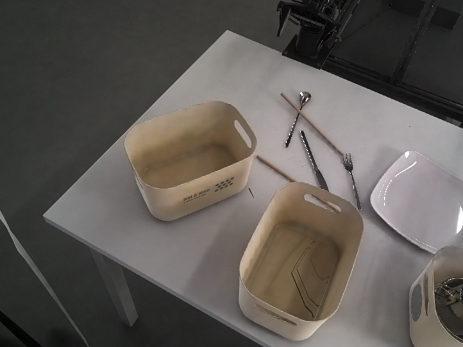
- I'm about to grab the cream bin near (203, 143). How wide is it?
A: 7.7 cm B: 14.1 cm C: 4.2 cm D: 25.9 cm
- D
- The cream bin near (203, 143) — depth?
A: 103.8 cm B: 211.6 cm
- A
